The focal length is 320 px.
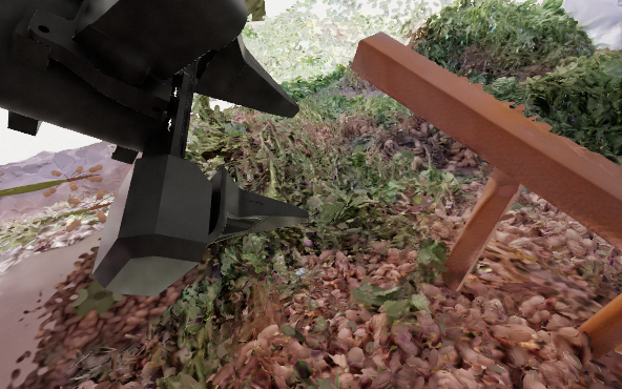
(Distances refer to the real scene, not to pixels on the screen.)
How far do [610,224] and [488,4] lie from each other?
1.61 m

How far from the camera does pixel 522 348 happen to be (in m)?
0.30

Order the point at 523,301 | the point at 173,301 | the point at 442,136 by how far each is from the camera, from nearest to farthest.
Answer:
the point at 523,301 < the point at 173,301 < the point at 442,136

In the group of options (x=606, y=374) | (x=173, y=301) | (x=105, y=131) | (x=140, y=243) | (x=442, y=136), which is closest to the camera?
(x=140, y=243)

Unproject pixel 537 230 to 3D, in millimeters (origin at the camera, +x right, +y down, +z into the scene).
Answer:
(318, 51, 450)

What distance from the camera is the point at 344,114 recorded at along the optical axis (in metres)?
0.91

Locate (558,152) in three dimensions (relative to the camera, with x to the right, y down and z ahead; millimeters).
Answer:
(201, -34, 260)

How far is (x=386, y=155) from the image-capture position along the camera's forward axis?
0.76 m

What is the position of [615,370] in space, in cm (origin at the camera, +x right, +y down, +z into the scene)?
(28.8, 16.7, 30.2)

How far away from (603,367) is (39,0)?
1.566ft

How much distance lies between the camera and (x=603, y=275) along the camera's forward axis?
380 mm

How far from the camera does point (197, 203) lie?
123 mm

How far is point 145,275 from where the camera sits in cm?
12.6

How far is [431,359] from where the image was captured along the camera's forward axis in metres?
0.29

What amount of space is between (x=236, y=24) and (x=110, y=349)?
0.40 metres

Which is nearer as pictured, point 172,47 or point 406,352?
point 172,47

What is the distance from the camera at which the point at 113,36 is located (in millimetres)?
115

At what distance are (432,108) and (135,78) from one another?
9.93 inches

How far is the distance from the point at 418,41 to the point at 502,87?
2.836ft

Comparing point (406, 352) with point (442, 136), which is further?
point (442, 136)

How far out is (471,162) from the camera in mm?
742

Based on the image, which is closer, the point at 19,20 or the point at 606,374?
the point at 19,20

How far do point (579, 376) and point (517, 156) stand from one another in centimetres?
21.2
